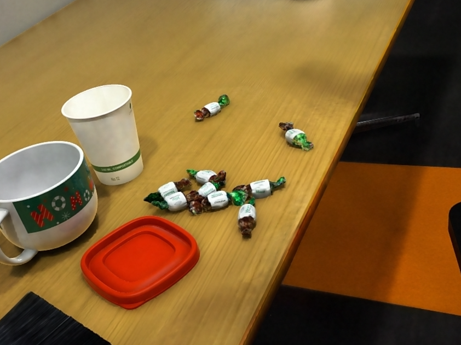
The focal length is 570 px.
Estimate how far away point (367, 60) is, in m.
0.883
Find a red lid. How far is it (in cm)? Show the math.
Position in the image: (136, 278)
Edge pixels: (95, 291), (184, 229)
Apparent span = √((184 - 95)² + (291 - 229)²) = 108 px
Physical span ≈ 11.4 cm
Distance = focal length · physical span / apparent span = 570 · 11.4 / 108 = 60.2 cm
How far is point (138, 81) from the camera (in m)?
1.009
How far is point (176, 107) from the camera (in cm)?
88.7
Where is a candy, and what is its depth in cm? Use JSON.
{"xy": [257, 186], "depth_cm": 64.4}
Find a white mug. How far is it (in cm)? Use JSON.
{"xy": [51, 214], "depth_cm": 60.0}
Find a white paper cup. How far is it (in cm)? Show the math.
Position in the image: (119, 153)
Edge pixels: (89, 89), (137, 176)
Apparent span = √((137 - 89)² + (176 - 89)²) = 99 px
Physical span ≈ 12.9 cm
Distance = focal length · physical span / apparent span = 570 · 12.9 / 99 = 74.3 cm
